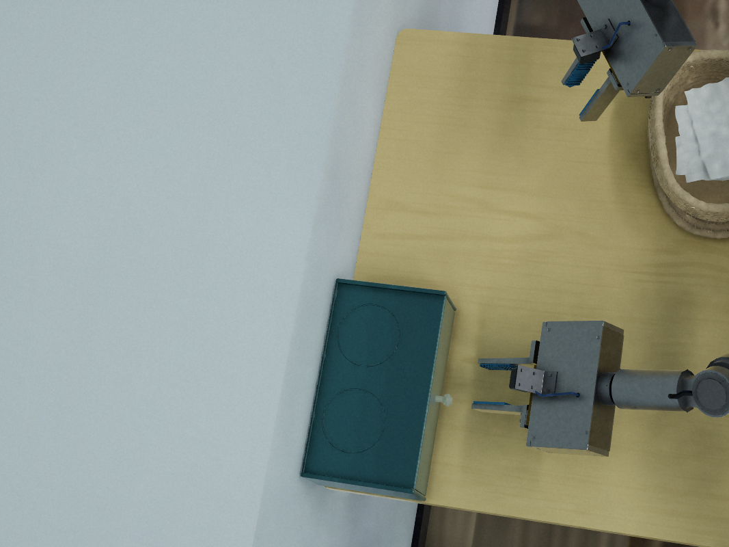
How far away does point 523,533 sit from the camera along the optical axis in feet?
7.844

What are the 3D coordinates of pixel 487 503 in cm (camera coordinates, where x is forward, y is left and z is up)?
(167.0, -14.8, -27.7)

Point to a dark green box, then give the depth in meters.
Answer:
[400, 359], 1.657 meters

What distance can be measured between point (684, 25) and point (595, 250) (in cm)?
35.2

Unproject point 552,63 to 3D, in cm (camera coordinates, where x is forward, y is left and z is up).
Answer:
(180.1, -24.4, 27.3)

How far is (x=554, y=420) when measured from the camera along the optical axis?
5.029 feet

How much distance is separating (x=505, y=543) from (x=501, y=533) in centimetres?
1.9

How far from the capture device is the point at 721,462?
1.625 meters

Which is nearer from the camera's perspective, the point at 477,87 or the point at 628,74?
the point at 628,74

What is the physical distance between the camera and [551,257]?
173.3 centimetres

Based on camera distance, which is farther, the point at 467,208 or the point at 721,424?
the point at 467,208

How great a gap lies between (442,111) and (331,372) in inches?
15.29

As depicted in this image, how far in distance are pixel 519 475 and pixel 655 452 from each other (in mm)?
164

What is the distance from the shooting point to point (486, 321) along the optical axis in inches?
68.09

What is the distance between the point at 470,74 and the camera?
1821 millimetres

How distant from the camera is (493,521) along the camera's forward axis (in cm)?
240.7

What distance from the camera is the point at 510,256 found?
1745 millimetres

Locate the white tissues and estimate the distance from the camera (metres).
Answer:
(719,142), 1.655 metres

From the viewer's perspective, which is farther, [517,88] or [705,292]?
[517,88]
